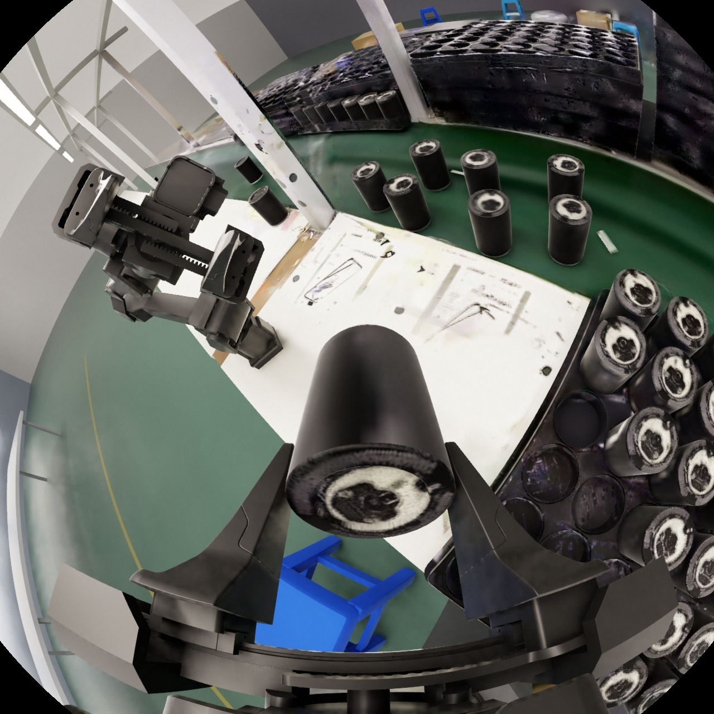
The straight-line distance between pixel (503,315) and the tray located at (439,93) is 583 mm.
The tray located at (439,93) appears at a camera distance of 541 mm.
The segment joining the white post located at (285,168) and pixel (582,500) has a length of 670 mm.
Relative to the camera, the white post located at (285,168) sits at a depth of 491 mm.
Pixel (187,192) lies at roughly 227 mm from the camera.
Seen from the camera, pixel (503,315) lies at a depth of 393 mm.
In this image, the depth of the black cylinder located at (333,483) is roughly 101 mm.
